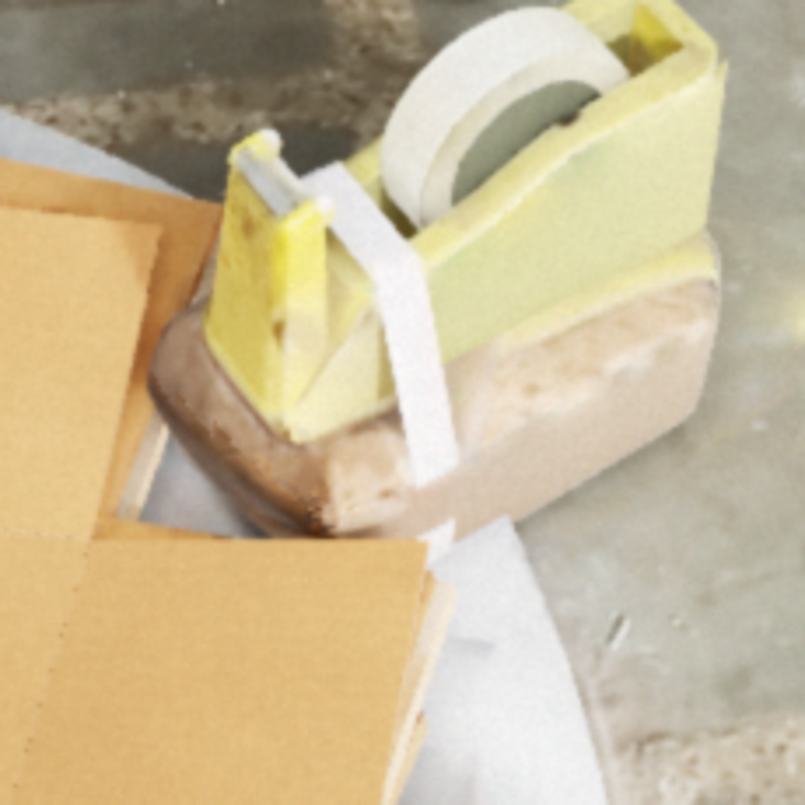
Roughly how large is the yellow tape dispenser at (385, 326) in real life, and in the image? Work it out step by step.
Physical size ≈ 27.4 cm
Endpoints: (171, 431), (713, 168)
Apparent size = sqrt((713 - 171)^2 + (431 - 168)^2) = 602 px
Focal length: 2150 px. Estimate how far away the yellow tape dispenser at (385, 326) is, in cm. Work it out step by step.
Distance = focal length * physical size / apparent size = 2150 * 27.4 / 602 = 97.9 cm
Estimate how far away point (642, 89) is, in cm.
95.3
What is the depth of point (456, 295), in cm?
94.5
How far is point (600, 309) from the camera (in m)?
1.009
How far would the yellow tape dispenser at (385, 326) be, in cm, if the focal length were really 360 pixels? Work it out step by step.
Distance = focal length * physical size / apparent size = 360 * 27.4 / 602 = 16.4 cm
